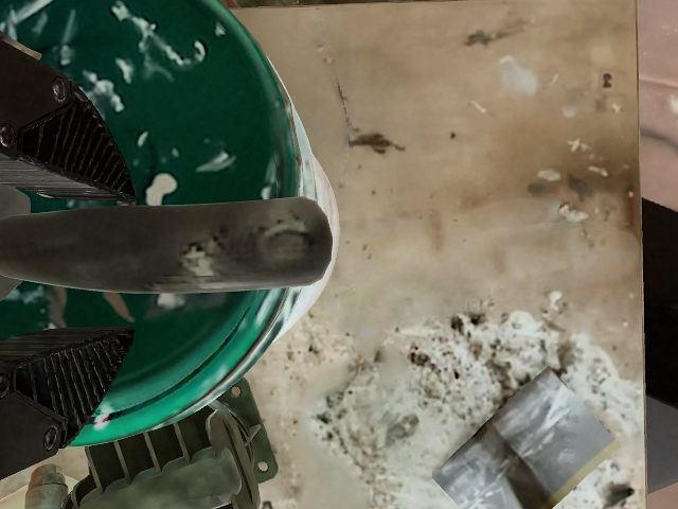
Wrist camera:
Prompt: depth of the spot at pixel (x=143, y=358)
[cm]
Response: 19.6

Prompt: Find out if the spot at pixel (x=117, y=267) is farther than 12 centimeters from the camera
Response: Yep

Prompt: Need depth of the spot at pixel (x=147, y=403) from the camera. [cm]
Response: 19.3

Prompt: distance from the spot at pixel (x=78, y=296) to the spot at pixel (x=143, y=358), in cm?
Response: 3.3

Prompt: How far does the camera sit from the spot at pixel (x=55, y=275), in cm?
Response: 16.8

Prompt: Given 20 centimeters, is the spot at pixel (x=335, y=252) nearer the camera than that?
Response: Nope

